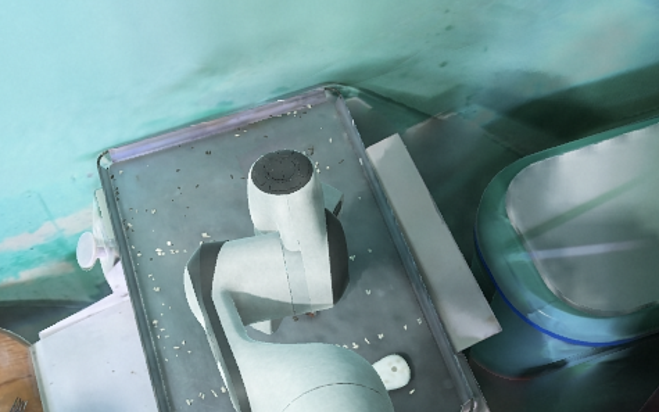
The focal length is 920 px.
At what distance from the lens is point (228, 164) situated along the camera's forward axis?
4.851 feet

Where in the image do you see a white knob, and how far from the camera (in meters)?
(83, 251), 1.433 meters

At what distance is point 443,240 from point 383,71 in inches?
14.45

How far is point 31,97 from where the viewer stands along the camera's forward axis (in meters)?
1.329

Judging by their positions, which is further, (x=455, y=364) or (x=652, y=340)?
(x=652, y=340)

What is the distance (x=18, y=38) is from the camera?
1.229 meters

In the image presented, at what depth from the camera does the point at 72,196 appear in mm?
1553

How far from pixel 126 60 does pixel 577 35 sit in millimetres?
853

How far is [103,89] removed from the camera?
136.4 cm

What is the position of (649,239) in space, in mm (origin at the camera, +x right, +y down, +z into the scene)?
(539, 56, 1545)

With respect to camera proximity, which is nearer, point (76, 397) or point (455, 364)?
point (455, 364)

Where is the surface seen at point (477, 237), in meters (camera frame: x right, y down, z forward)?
(0.257, 0.055, 1.597)

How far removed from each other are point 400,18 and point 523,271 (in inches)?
18.21

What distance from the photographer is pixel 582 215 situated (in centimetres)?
157.2

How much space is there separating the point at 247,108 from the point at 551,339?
63.2cm

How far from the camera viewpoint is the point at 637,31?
1.782m

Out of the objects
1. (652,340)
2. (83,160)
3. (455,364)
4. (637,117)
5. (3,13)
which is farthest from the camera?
(637,117)

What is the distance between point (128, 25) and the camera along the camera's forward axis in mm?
1279
